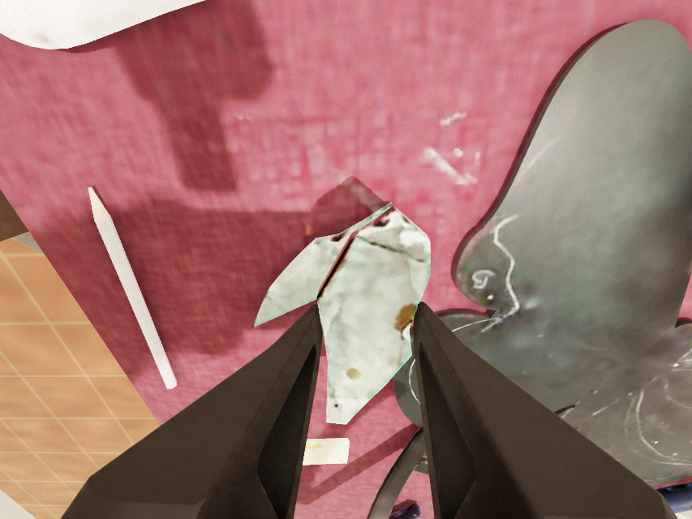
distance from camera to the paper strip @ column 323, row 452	22.1 centimeters
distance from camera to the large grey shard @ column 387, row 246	9.4 centimeters
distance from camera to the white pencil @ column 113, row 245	14.5 centimeters
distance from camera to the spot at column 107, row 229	14.1 centimeters
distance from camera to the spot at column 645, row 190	11.1 centimeters
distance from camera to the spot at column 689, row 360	14.9 centimeters
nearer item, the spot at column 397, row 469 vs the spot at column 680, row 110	the spot at column 680, row 110
